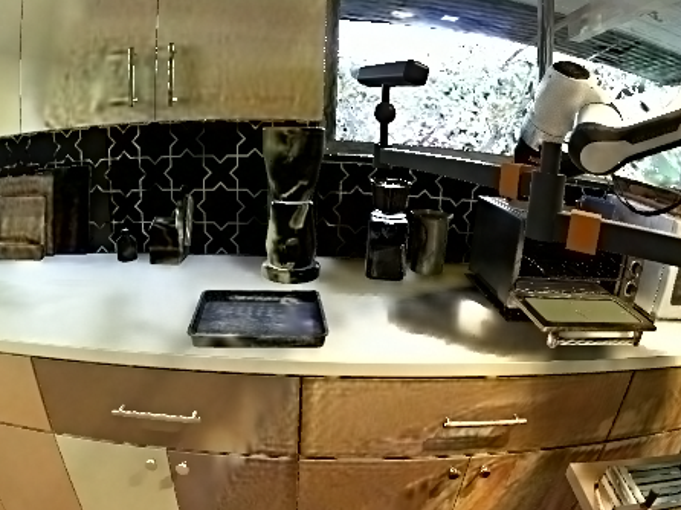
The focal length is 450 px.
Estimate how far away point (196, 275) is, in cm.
125.8
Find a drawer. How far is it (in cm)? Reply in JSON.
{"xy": [666, 400], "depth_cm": 89.1}
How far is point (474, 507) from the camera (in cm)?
100.4
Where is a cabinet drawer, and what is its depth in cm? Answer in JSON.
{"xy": [411, 420], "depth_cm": 89.5}
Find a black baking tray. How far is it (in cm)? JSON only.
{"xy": [208, 330], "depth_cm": 93.7}
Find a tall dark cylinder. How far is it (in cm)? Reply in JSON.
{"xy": [284, 205], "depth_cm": 115.7}
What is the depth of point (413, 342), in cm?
91.6
